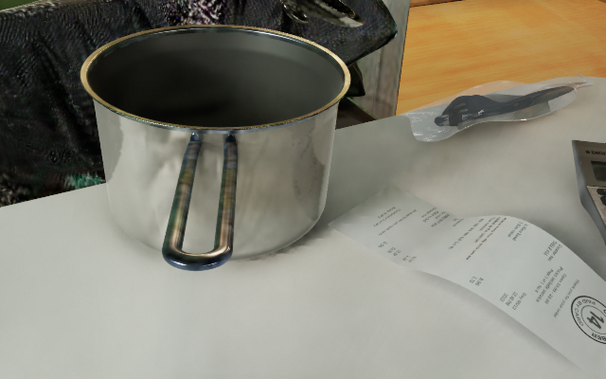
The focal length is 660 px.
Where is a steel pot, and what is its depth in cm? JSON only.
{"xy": [237, 99], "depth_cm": 53.0}
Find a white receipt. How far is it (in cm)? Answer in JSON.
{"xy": [511, 262], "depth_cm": 42.1}
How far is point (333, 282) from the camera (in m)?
0.420
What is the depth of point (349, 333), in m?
0.384
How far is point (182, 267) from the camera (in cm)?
24.6
